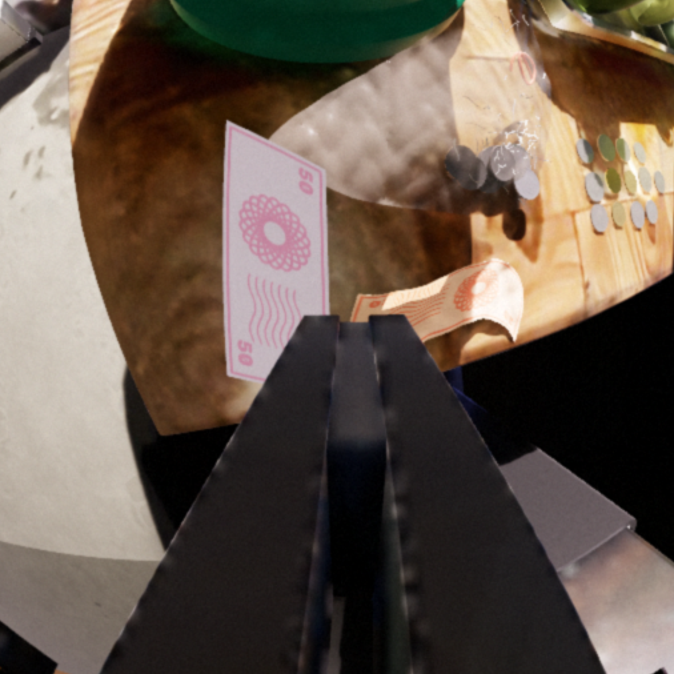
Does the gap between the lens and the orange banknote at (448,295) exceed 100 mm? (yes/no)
yes
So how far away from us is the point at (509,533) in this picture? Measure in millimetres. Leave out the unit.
17
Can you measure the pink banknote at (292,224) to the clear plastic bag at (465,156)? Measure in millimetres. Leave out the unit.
120
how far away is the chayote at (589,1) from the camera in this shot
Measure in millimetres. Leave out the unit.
159
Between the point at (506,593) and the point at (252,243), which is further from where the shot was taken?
point at (252,243)
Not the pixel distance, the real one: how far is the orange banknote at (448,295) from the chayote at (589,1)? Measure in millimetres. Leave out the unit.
336
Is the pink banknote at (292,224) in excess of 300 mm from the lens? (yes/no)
no
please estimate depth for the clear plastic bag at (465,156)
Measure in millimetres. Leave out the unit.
194
